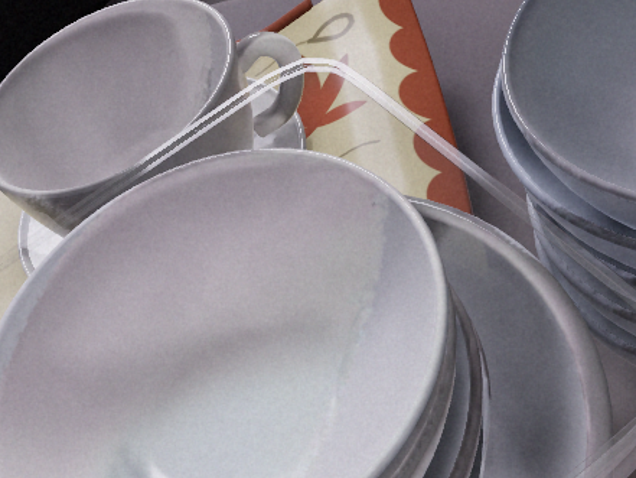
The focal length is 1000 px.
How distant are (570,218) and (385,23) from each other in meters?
0.198

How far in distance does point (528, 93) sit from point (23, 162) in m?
0.206

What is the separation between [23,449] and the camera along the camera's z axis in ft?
0.746

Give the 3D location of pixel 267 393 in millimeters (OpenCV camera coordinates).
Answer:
(-12, 37, 241)

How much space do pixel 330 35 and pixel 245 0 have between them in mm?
120

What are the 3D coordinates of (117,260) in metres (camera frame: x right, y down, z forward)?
(-0.052, 0.006, 0.258)

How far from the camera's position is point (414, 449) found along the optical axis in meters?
0.192

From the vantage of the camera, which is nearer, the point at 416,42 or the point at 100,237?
the point at 100,237

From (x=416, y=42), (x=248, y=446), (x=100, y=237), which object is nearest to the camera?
(x=248, y=446)

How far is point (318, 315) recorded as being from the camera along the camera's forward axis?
0.248 m

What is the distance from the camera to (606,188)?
0.220 meters

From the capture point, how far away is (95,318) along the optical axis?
0.255m

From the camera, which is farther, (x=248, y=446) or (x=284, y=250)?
(x=284, y=250)

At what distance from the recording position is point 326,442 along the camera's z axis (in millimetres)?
226

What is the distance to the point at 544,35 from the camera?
0.892ft

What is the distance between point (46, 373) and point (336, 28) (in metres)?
0.226

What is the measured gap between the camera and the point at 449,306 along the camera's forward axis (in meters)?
0.211
